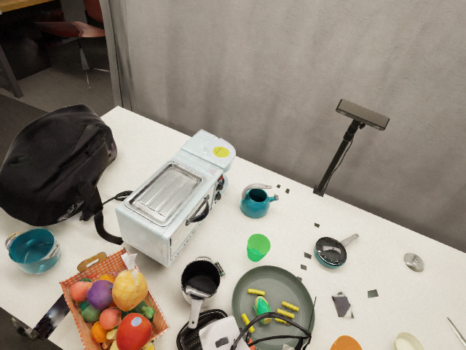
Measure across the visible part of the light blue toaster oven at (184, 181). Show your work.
Real size ~ 47.2 cm
Opposite edges: (134, 247), (218, 137)
Size in the image = sqrt((218 - 134)**2 + (247 - 137)**2) = 138 px
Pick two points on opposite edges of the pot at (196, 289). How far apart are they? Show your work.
Real size ~ 9.7 cm
Opposite edges: (183, 293), (218, 290)
Size in the image = sqrt((218 - 183)**2 + (293 - 290)**2) = 35 px
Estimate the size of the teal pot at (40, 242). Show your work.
Real size ~ 13.5 cm
Opposite edges: (22, 231), (47, 270)
Size in the image = sqrt((47 - 22)**2 + (270 - 231)**2) = 46 px
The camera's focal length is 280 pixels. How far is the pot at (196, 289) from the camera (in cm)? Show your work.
Depth = focal length * real size / size in the image = 280 * 9.7 / 35 = 77.6 cm
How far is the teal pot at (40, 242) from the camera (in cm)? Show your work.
Depth = focal length * real size / size in the image = 280 * 13.5 / 46 = 82.2 cm
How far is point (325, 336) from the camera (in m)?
0.818
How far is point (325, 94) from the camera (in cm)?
137.6
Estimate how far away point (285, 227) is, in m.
1.062
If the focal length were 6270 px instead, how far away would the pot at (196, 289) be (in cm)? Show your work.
Depth = focal length * real size / size in the image = 6270 * 9.7 / 35 = 1737.7 cm
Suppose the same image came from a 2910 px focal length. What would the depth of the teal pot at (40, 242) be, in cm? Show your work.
Depth = focal length * real size / size in the image = 2910 * 13.5 / 46 = 854.0 cm
